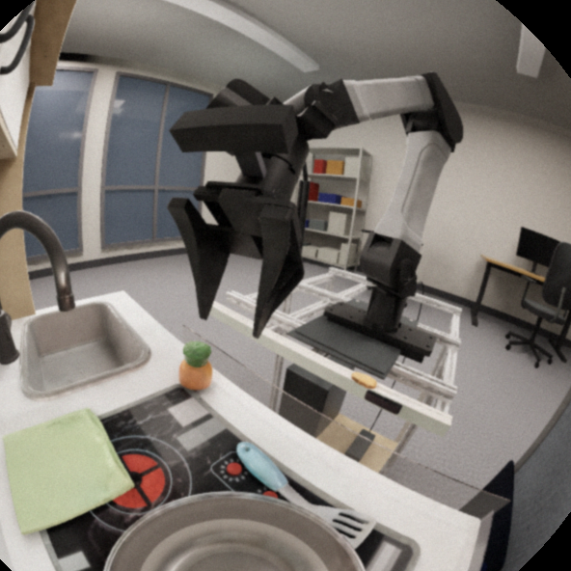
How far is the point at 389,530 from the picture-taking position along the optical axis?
0.11m

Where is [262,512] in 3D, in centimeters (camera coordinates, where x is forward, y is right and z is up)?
(10.7, -1.0, -13.0)

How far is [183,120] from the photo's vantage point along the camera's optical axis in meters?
0.16

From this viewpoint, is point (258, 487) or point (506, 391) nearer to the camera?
point (258, 487)

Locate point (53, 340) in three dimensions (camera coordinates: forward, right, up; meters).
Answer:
(0.318, -0.410, -0.096)

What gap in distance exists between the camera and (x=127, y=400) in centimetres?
20.8

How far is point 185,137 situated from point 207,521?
10.30 inches

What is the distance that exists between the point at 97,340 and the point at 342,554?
495 millimetres

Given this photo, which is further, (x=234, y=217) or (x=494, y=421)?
(x=494, y=421)

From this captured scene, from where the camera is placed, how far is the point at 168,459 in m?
0.16

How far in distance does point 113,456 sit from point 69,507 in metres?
0.06

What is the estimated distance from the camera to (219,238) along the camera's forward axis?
0.25 metres

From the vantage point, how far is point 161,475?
140 mm

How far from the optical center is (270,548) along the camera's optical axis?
0.10 m

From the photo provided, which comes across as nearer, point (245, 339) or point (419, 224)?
point (419, 224)

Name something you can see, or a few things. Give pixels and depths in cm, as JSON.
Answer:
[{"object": "green folded cloth", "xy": [66, 475], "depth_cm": 10.1}, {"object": "slotted spatula", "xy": [261, 464], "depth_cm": 16.1}]

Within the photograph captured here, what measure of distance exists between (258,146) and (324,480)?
255mm

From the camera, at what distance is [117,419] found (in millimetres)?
178
